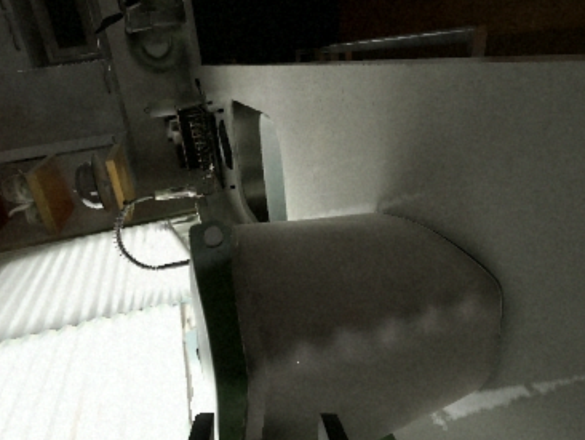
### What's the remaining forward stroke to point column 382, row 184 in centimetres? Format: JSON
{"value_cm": 28.1}

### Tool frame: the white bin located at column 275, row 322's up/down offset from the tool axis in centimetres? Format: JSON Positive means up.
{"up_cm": 1.6}

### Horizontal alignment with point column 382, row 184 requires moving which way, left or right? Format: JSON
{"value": "right"}

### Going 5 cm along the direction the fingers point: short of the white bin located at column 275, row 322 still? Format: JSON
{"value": true}

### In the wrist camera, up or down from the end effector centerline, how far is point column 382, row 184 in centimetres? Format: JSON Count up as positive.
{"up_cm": 11.1}

